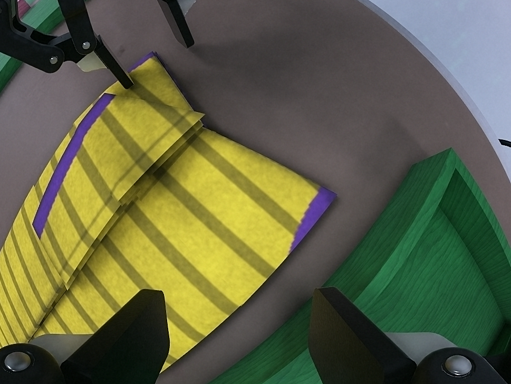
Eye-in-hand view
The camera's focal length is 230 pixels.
The spot at pixel column 285, row 241 — depth? Tell me briefly. -> Approximately 4.5 inches.
Is the spot at pixel column 285, row 241 right of the gripper or left of it? Answer in a sentence. -> That's right.
How far does the spot at pixel column 213, row 11 sit from the gripper fingertips? Tell me briefly. -> Close to 8.1 inches.
how much further does the gripper need to advance to be level with the spot at pixel column 253, row 268
Tell me briefly. -> Roughly 2.1 inches ahead of the tips.
What lateral offset separates the spot at pixel column 253, row 268 from the gripper's fingertips? Answer in a sentence. -> My estimate is 0.3 inches to the right.
